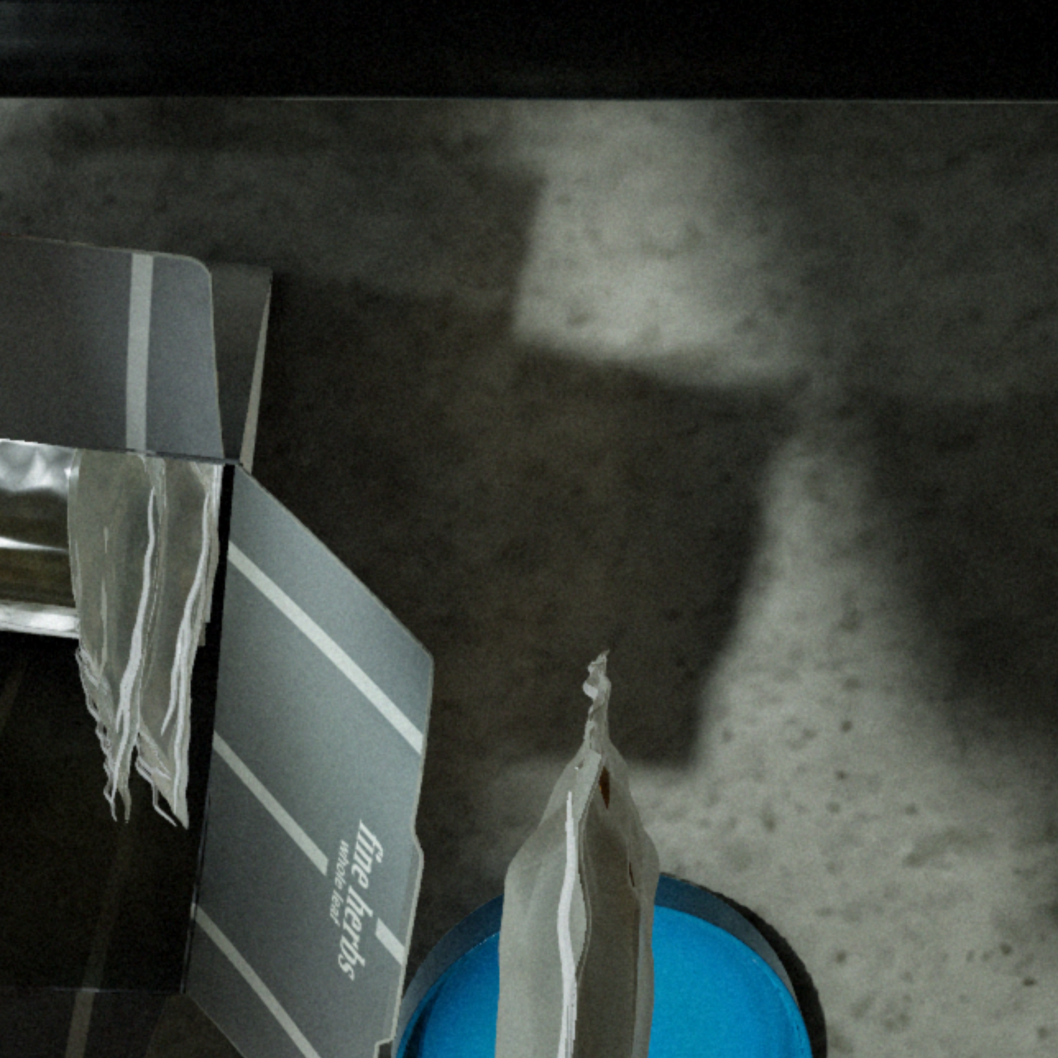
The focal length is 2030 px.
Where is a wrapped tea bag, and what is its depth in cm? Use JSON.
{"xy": [579, 848], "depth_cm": 13.9}
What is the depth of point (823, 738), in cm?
44.3
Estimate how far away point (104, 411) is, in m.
0.273
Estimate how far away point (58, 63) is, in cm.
33.7
